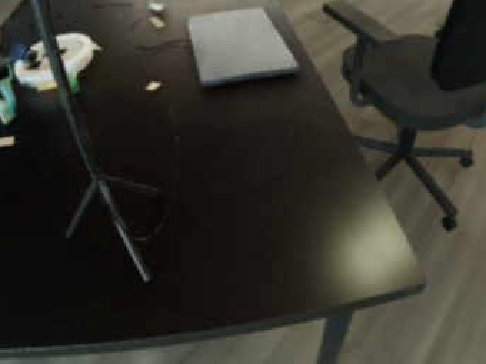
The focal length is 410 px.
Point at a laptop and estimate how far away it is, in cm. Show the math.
Pixel: (242, 33)
Endpoints: (194, 52), (281, 38)
Span in the image = √((281 − 194)² + (52 − 38)²) = 88 px
Physical span ≈ 17.3 cm
Distance from the camera = focal length × physical span ÷ span in the image = 410 × 17.3 ÷ 88 = 80.6 cm
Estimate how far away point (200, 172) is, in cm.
54.7
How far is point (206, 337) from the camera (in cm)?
39.9
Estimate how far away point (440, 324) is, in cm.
114.7
